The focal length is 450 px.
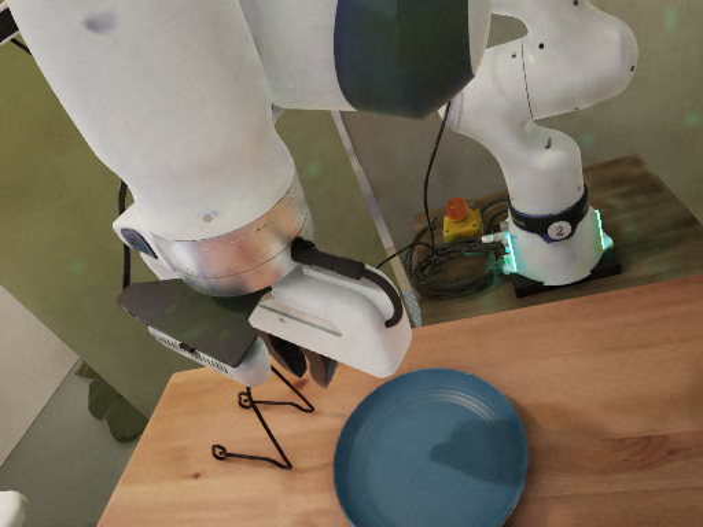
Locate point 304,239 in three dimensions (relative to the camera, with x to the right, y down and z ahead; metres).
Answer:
(-0.027, -0.014, 0.264)

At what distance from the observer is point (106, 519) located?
0.563m

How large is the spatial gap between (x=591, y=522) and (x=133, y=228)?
0.416 m

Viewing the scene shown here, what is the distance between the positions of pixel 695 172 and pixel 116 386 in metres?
1.579

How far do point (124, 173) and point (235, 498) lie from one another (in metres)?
0.442

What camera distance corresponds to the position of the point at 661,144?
108.5cm

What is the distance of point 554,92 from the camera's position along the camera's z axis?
0.581 metres

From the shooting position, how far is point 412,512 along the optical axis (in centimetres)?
42.9

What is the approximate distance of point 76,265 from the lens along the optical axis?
1050 mm

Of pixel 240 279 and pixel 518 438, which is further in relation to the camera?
pixel 518 438

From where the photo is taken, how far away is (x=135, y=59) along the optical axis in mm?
162

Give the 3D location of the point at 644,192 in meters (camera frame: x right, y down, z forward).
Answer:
(0.567, -0.137, 0.879)

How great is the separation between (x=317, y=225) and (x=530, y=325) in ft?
2.572

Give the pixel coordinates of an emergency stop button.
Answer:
(457, 224)

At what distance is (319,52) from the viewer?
216mm

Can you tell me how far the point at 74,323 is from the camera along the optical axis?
1.106 meters

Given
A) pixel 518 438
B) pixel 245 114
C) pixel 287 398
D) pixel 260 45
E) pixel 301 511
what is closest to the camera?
pixel 245 114

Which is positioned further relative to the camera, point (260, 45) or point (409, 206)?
point (409, 206)
